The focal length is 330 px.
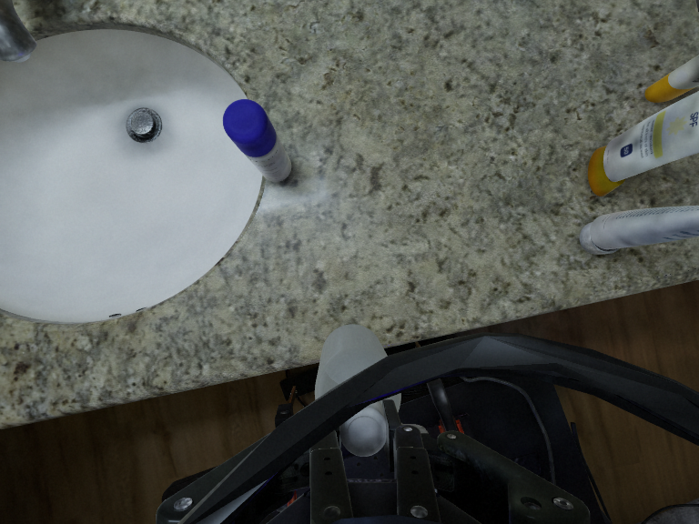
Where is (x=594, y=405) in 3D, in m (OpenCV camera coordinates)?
(0.898, 0.525, 1.211)

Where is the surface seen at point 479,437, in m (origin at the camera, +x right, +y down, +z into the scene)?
(0.190, 0.256, 0.484)

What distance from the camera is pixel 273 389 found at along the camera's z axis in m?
1.21

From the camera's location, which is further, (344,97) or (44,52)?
(44,52)

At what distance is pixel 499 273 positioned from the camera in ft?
1.23

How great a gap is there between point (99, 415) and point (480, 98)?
5.074ft

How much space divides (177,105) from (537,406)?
2.365ft

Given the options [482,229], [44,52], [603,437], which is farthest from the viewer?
[603,437]

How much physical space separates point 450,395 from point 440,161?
0.33m

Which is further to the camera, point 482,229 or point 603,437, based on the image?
point 603,437

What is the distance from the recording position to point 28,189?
0.49 meters

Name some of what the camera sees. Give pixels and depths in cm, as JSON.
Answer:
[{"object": "small bottle", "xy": [269, 162], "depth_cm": 31.2}]

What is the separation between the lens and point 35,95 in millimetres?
476

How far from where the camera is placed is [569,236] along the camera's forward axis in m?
0.38

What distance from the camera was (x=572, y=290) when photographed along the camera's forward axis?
1.224 feet

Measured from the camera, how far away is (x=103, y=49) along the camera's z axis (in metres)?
0.47

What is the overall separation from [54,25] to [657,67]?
700mm

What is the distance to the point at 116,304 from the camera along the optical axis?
44.0 cm
